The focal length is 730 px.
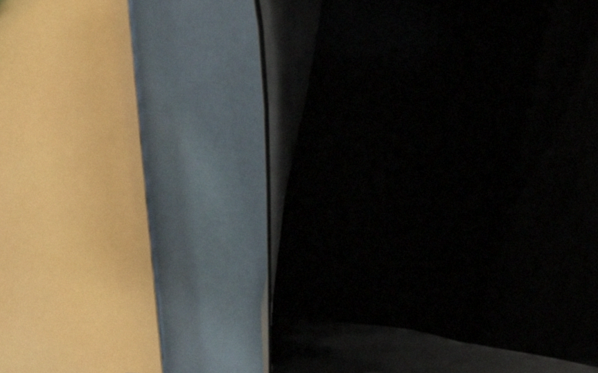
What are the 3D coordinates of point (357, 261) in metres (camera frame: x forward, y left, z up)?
(0.489, -0.039, -0.050)

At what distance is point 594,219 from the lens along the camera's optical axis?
11.97 inches

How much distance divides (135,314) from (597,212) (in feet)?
1.007

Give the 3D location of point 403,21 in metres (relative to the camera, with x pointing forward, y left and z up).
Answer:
(0.491, -0.070, 0.110)

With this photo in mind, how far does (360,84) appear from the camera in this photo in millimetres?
494

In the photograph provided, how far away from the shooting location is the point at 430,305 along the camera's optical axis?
48.0 centimetres

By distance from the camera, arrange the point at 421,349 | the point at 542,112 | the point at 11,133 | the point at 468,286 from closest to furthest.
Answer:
the point at 421,349, the point at 542,112, the point at 468,286, the point at 11,133

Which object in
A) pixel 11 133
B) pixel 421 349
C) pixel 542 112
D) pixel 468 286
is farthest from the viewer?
pixel 11 133

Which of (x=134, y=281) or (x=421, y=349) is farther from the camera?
(x=134, y=281)

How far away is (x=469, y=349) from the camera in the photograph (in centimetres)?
21.3

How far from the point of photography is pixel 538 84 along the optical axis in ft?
1.402

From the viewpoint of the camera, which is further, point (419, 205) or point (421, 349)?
point (419, 205)

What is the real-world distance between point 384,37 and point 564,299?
225 millimetres

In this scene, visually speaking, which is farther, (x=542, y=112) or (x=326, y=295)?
(x=326, y=295)

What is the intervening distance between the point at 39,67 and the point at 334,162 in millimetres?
218

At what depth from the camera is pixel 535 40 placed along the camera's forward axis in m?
0.475

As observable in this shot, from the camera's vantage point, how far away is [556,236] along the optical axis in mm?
352

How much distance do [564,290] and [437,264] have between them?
14.4cm

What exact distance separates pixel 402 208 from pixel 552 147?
0.134m

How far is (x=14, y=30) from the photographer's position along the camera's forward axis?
517 millimetres

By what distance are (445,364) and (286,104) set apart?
17.0 centimetres

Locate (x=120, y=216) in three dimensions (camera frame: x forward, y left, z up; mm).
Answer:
(494, 121, -20)

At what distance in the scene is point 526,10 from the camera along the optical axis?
1.538 feet
